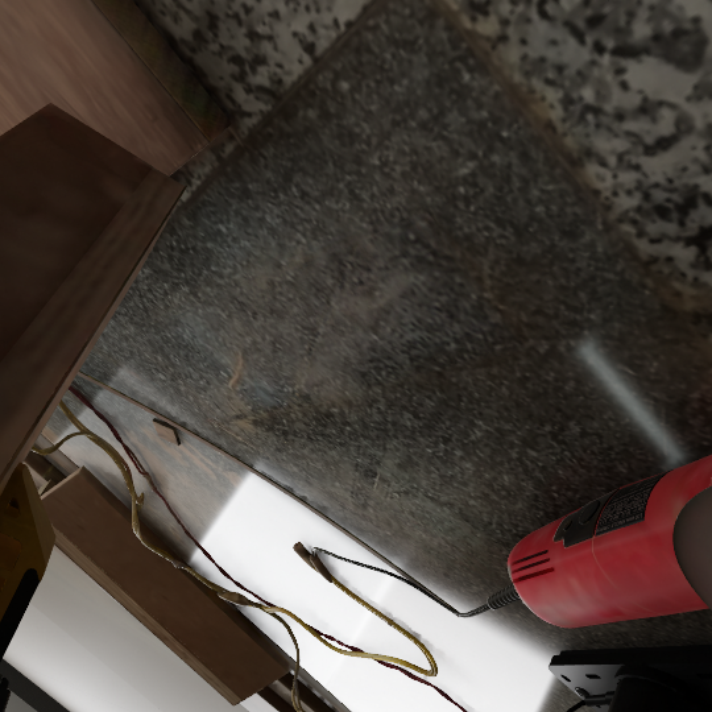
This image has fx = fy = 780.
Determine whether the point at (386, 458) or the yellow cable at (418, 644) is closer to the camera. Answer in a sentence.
The point at (386, 458) is closest.
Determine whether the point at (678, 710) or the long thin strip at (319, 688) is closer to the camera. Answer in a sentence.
The point at (678, 710) is closest.
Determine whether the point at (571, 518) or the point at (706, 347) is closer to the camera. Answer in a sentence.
The point at (706, 347) is closest.
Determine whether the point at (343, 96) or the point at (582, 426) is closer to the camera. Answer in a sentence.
The point at (343, 96) is closest.
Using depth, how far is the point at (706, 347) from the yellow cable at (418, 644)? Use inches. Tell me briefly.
Somewhere around 21.6 inches.
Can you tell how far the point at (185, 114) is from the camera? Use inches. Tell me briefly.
Approximately 15.9 inches.
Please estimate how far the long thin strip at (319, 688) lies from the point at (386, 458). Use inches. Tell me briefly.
Around 28.9 inches.
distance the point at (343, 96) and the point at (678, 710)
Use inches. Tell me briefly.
About 18.3 inches apart.
